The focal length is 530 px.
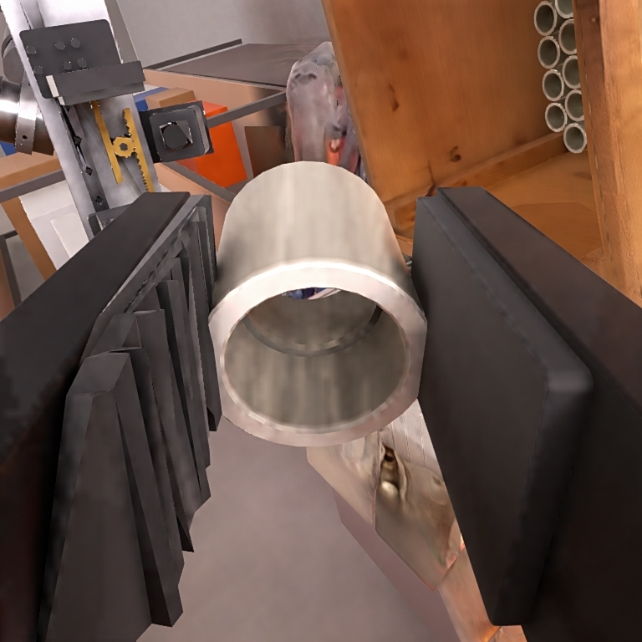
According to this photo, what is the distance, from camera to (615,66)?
0.833ft

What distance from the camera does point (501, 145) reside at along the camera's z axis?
0.595m

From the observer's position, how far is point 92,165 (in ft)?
0.869

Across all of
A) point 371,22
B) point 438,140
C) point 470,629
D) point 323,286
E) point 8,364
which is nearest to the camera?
point 8,364

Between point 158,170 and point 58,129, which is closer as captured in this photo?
point 58,129

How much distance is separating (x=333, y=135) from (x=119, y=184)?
98.6 cm

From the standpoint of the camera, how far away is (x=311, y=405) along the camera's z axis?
0.084 metres

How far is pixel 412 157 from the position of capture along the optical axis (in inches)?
21.77

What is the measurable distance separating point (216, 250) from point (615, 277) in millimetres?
798

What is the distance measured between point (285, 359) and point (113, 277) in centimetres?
4.7

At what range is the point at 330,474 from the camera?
2.032 ft

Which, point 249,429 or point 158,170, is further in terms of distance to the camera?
point 158,170

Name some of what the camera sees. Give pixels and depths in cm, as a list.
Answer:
- pipe fitting (293, 394): 8.6 cm

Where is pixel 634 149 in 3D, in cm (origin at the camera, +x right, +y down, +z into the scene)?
(16.1, -8.8, 27.4)

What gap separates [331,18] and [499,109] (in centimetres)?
21.3

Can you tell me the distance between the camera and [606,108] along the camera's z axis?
26.5 cm

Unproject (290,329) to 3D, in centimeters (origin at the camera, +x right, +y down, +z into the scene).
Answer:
(-0.6, 0.2, 10.0)

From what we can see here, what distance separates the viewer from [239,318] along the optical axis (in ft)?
0.221
